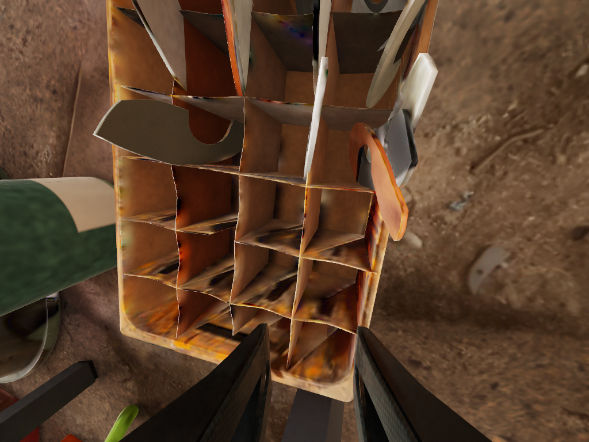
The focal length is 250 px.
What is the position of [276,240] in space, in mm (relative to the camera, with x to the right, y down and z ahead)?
(-16, 18, 232)

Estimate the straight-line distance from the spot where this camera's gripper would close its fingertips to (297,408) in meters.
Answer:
0.222

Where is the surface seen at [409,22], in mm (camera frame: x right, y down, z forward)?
(70, -121, 152)

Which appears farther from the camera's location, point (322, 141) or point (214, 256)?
point (214, 256)

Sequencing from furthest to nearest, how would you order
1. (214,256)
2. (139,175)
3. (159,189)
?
1. (214,256)
2. (159,189)
3. (139,175)

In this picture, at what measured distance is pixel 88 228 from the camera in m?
0.325

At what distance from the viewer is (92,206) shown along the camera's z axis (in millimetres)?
337

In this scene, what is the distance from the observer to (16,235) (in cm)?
25.9

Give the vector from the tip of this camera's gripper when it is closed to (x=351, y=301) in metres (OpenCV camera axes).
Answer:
(0.052, 0.038, 0.161)

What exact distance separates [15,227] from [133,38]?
0.228 m

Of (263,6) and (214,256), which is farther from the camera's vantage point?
(214,256)

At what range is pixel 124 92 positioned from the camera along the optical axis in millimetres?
217

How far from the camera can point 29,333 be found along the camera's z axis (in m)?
0.473

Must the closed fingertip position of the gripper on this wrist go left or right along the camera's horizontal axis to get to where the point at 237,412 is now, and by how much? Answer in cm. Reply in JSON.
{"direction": "left", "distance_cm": 1.9}

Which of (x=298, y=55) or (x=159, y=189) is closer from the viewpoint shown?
(x=298, y=55)

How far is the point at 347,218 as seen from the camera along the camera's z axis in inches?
11.54

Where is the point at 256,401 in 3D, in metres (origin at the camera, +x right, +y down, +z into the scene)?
(-0.012, 0.057, 0.078)

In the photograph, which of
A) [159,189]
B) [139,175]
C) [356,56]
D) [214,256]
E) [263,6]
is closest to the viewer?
[263,6]

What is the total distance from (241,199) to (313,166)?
2.61 inches

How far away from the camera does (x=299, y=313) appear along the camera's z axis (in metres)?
0.225

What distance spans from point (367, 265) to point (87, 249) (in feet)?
1.155

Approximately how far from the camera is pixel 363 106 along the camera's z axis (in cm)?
26.6

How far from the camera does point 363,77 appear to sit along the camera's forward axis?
26.1 centimetres

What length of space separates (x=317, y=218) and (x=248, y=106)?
0.466 feet

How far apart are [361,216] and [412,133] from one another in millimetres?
170

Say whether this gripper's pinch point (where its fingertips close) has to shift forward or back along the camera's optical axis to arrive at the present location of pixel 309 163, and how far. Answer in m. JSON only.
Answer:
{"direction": "forward", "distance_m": 0.080}

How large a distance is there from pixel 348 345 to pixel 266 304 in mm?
93
